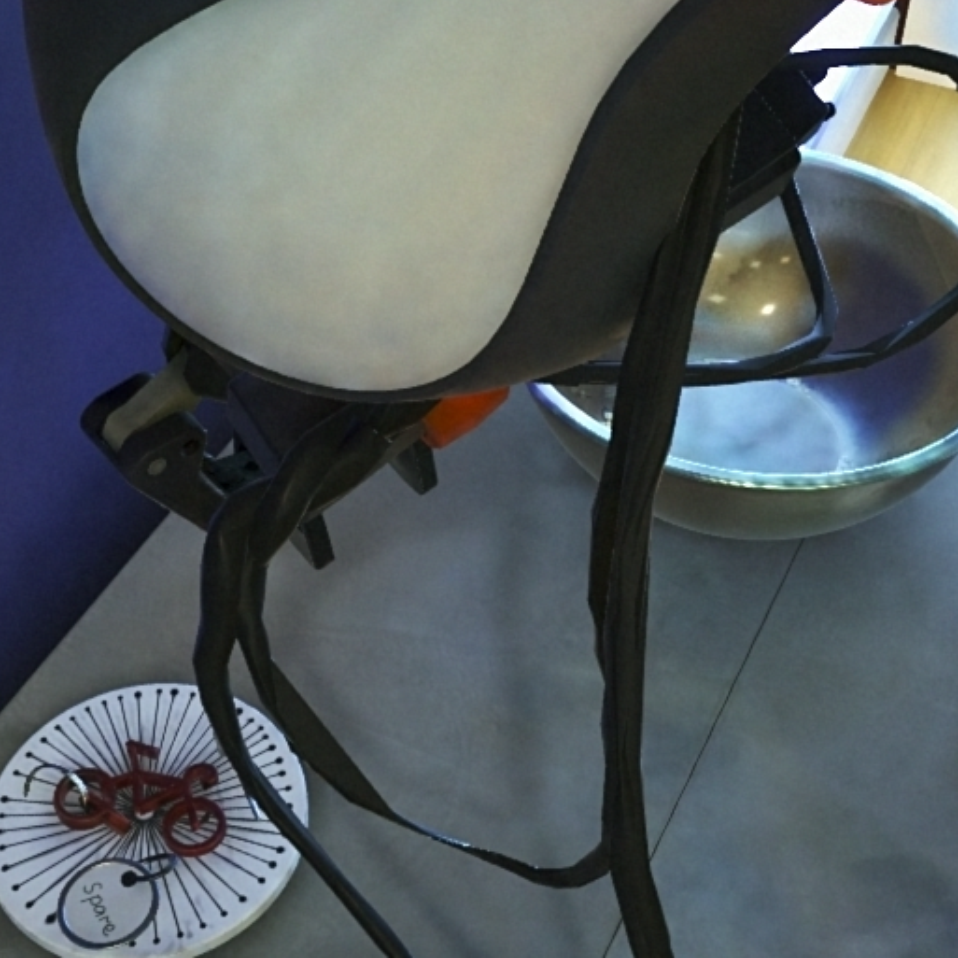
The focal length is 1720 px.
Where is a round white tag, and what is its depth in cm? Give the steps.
Pixel: (120, 893)
Edge pixels: (58, 907), (160, 899)
Size in pixels = √((160 − 58)² + (907 − 899)²) = 102 px
True size ≈ 3.1 cm
Distance = focal length × true size ÷ size in pixels = 1720 × 3.1 ÷ 102 = 52.3 cm
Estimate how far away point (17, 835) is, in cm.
54.9
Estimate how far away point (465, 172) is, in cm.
21.0
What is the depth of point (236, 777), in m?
0.56
